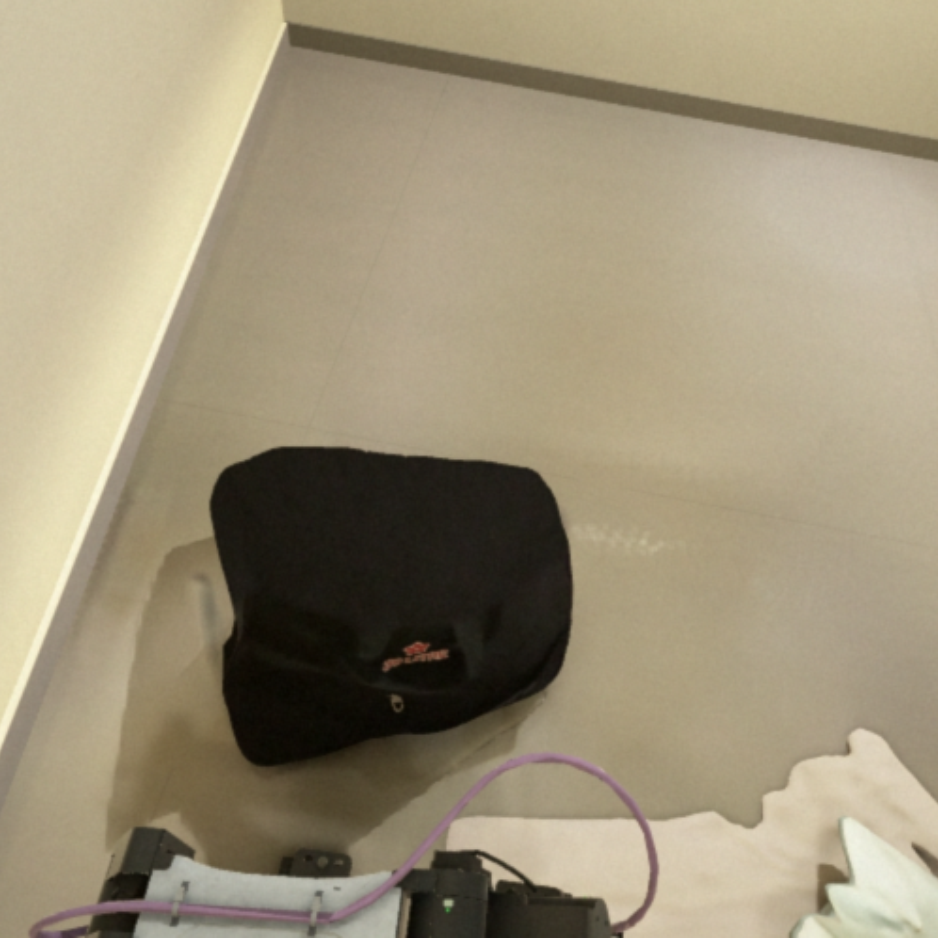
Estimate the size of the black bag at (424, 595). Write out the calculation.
Real span: about 42.2 cm
Endpoints: (234, 609), (572, 585)
Span in the image = sqrt((572 - 234)^2 + (609 - 585)^2) = 339 px
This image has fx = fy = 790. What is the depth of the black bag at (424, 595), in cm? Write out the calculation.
Depth = focal length * real span / span in the image = 790 * 42.2 / 339 = 98.3 cm
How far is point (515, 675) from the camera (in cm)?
105.0
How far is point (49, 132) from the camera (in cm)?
97.6
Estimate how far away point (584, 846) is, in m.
1.018
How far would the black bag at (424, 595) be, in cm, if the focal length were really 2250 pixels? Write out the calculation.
Depth = focal length * real span / span in the image = 2250 * 42.2 / 339 = 280.1 cm
